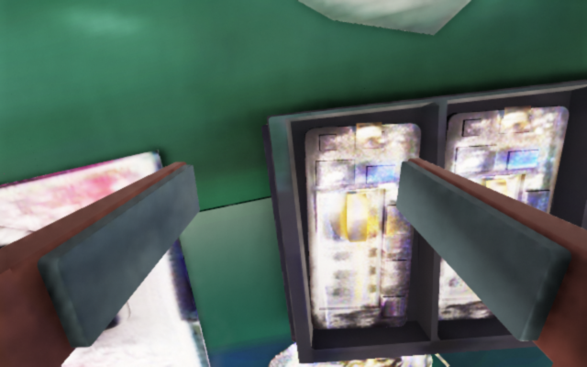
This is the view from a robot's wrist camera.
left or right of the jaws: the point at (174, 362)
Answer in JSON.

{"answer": "left"}

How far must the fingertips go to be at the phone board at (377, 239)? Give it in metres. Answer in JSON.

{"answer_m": 0.103}

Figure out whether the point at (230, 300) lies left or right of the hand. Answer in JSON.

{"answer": "left"}

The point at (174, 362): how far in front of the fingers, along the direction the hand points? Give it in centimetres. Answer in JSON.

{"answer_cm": 8.0}

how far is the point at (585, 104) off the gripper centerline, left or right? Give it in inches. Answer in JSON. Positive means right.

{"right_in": 7.0}

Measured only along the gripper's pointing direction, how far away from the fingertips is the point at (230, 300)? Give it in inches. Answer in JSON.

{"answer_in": 3.4}

